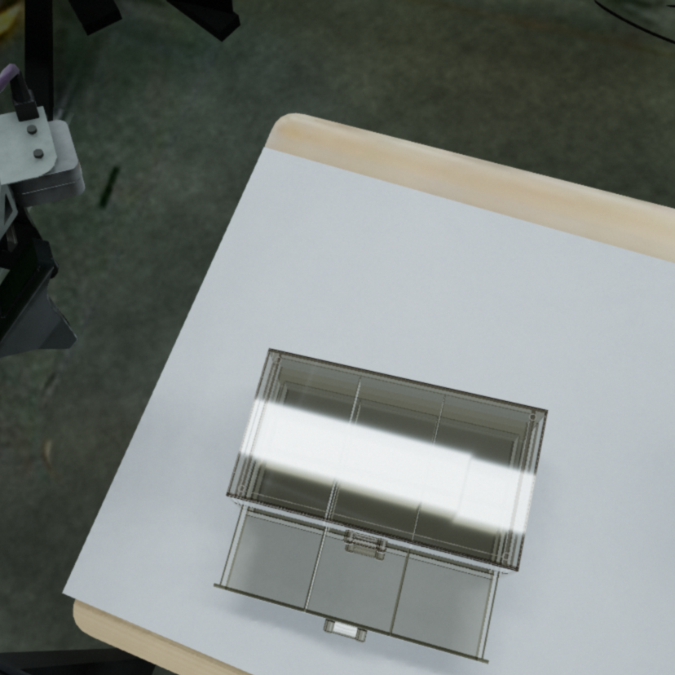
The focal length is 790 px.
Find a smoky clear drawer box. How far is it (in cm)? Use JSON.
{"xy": [357, 547], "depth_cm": 68.5}
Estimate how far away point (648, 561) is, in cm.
69.6
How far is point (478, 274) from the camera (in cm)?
79.4
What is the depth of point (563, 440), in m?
0.735
